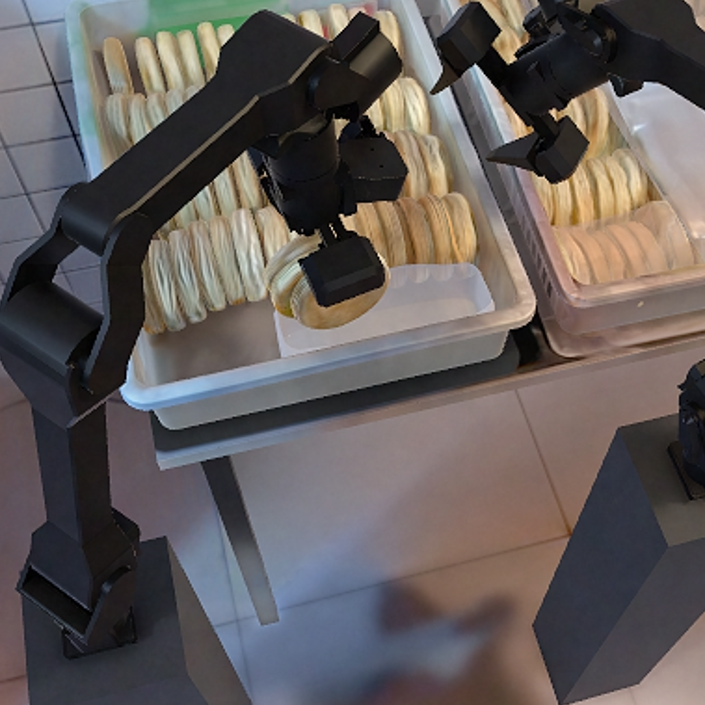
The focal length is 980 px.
In camera coordinates, the cookie seen at x=190, y=287 has a depth of 1043 millimeters.
Checking the plastic tray seen at x=571, y=309 against point x=685, y=43, the one with less depth is point x=685, y=43.
Point x=270, y=400 has a depth from the camera of 1025 millimeters.
From the lens, point x=655, y=192 is about 1101 millimeters away.
The range from the camera to point x=456, y=341 is 1010 millimeters.
The range from the camera to point x=49, y=298 is 650 millimeters.
Relative to the camera, point x=436, y=263 sits at a depth of 1076 millimeters.
Looking through the camera, point x=278, y=298 is about 941 millimeters away.
